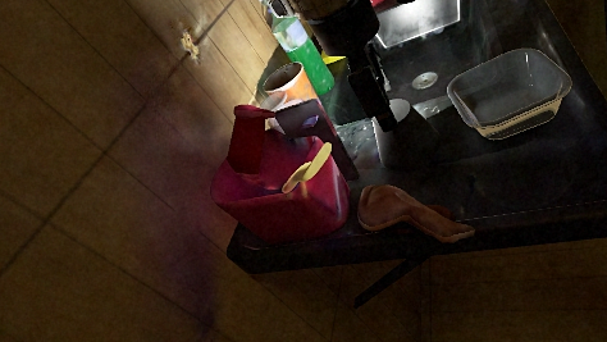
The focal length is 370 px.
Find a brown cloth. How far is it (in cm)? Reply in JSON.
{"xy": [391, 200], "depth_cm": 41.2}
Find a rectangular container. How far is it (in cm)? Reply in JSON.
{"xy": [494, 105], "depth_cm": 52.8}
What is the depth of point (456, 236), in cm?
39.0
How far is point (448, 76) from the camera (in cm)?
82.2
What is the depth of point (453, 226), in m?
0.394
